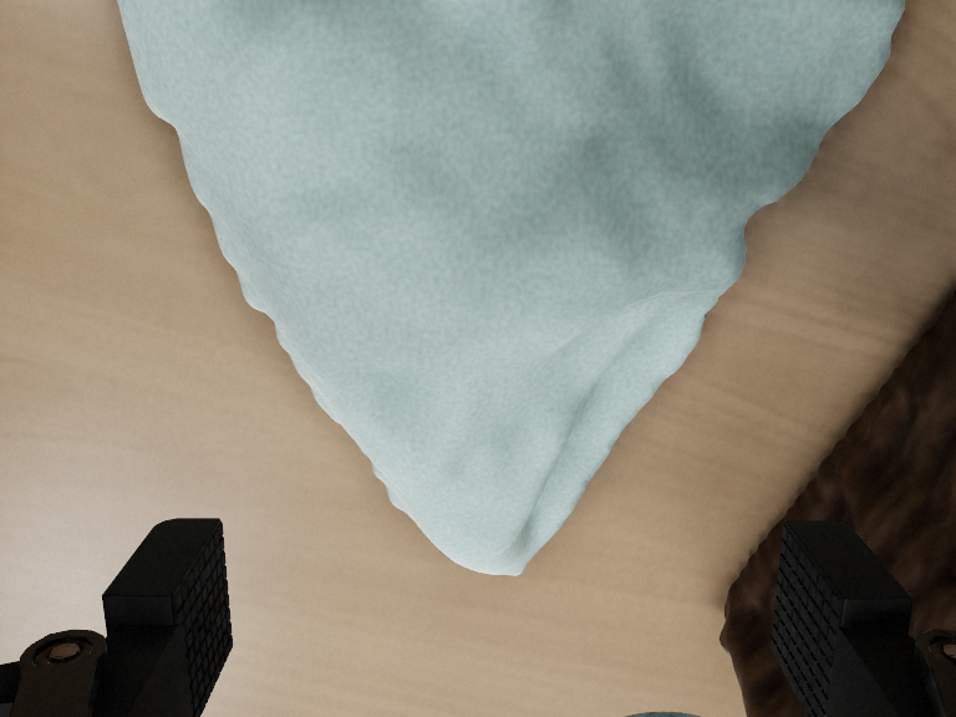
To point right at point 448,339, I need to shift 7 millimetres to the left and 25 millimetres up.
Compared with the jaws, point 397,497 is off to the left.
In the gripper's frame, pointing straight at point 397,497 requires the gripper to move down.
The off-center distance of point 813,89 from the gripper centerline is 45 millimetres to the right.
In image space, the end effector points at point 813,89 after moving up.
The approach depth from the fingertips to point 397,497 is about 68 millimetres.
